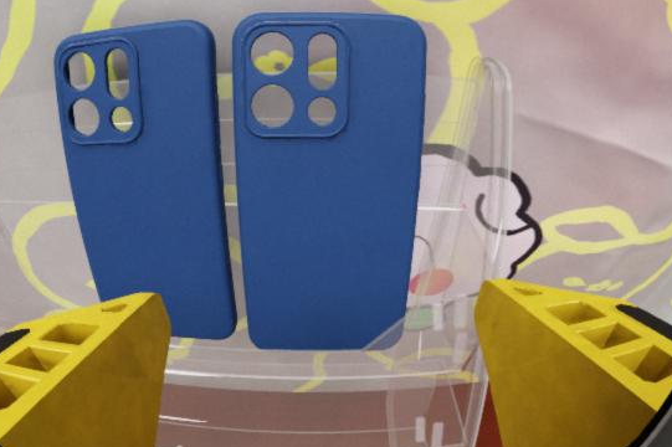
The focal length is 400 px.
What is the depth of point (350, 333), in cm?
17.7
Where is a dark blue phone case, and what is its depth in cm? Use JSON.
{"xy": [317, 193], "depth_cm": 15.5}
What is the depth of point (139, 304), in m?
0.08
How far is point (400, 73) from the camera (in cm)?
14.2
